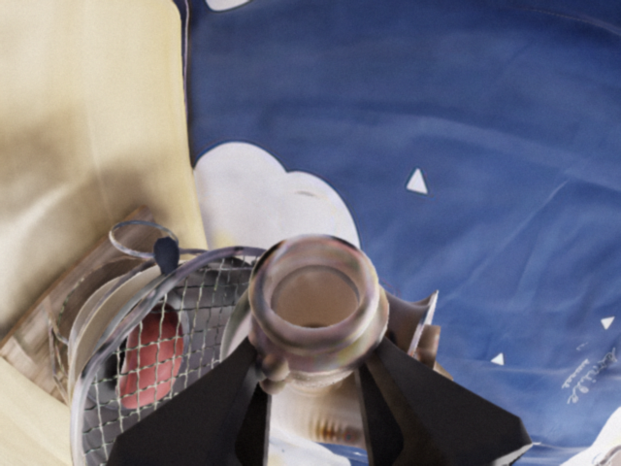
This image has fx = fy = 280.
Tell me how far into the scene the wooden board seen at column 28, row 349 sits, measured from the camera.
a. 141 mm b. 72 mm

a.

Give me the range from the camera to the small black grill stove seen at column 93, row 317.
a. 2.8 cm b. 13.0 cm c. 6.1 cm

b.

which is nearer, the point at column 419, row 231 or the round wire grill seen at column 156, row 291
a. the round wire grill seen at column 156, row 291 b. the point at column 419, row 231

a.

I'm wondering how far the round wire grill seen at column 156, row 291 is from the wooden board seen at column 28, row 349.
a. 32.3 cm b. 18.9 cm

b.

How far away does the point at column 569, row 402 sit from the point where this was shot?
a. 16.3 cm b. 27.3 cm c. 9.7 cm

b.

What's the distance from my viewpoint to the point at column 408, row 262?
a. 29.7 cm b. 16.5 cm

a.

